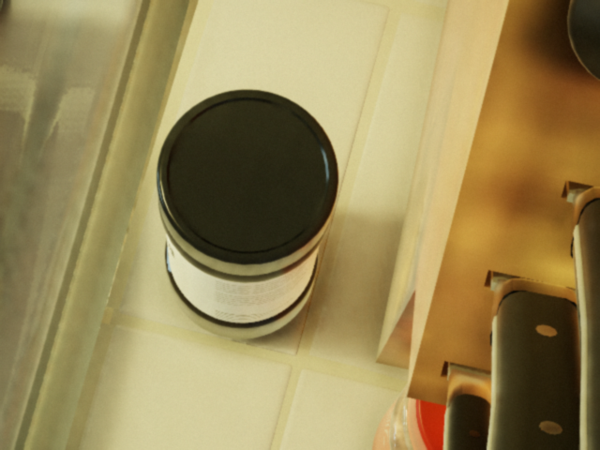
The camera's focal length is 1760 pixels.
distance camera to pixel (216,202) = 438 millimetres
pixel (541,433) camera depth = 311 millimetres
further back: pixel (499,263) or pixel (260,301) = Pixel (260,301)
